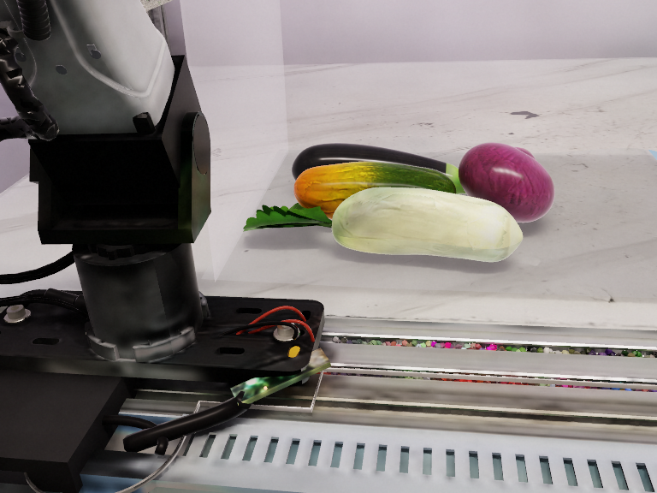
[request] The purple onion at x=531, y=201 is how far from the camera? Measure in centimeters. Digits only.
[reply] 48.2
[request] Under 30 centimetres from the camera, the white long radish at x=464, y=225?
[reply] No.
[request] From this vantage point, how far off is point x=8, y=22? Measure in centimeters. Digits only.
[reply] 26.8
[request] Find the depth of point x=197, y=123. Measure in centimeters. Digits only.
[reply] 34.8
[request] Judge whether point x=316, y=125 lies more than 200 centimetres away from the camera.
[reply] No.
[request] Depth to point x=608, y=56, please. Measure in centimeters. Digits only.
[reply] 102.0
[request] I want to know how far point x=488, y=376 is from the camera. Measure in centimeters. Digits only.
[reply] 36.6
